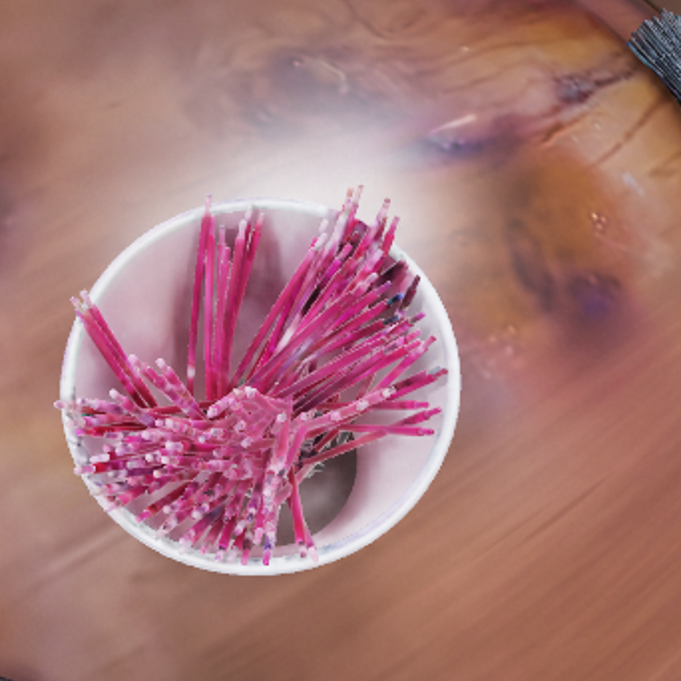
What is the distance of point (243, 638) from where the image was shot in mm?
171

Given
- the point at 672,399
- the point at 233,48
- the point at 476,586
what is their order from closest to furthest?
1. the point at 476,586
2. the point at 672,399
3. the point at 233,48

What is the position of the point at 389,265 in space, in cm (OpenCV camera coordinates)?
(1.0, -1.5, 12.9)

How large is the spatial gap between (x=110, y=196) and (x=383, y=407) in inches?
6.05

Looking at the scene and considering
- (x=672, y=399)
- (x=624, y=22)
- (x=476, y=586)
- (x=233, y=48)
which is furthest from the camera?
(x=624, y=22)

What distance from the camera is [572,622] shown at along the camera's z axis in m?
0.181

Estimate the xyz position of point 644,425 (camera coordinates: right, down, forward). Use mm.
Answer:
(109, 27, 210)

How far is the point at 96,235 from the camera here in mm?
218

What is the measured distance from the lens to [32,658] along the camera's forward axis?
0.161 metres

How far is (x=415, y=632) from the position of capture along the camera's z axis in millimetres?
176

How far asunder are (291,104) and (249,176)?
4.1 centimetres

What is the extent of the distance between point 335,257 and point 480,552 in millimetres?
110

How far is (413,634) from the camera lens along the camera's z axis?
17.6 centimetres

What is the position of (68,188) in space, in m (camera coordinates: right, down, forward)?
(-0.102, -0.060, 0.225)

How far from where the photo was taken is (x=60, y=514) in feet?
0.589

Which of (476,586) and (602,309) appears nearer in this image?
(476,586)

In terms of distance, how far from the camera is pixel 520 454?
201 mm

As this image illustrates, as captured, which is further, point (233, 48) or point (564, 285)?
point (233, 48)

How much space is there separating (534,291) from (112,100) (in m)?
0.184

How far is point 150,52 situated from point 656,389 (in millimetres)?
247

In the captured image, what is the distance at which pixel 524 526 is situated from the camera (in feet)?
0.630

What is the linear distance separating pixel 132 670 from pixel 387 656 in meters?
0.077

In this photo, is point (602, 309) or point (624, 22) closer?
point (602, 309)
